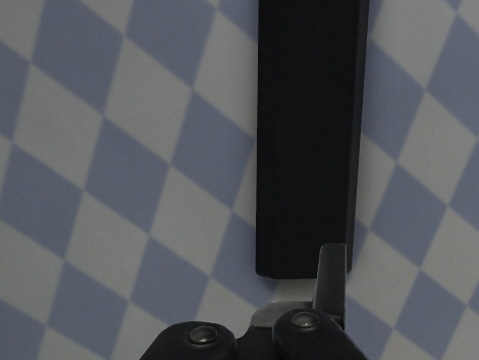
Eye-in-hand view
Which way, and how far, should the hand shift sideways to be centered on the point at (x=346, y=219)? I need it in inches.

1.3 in to the left

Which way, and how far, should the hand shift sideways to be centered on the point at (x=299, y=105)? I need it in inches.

2.1 in to the left

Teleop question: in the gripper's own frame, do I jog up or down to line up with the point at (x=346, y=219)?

down

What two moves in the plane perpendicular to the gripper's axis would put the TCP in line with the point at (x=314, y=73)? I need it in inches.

1.8 in to the left, then 1.2 in up

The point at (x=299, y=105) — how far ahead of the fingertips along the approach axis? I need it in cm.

11.3 cm

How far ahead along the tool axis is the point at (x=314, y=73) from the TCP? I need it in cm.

11.5 cm

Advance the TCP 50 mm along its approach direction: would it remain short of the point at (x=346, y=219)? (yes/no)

yes

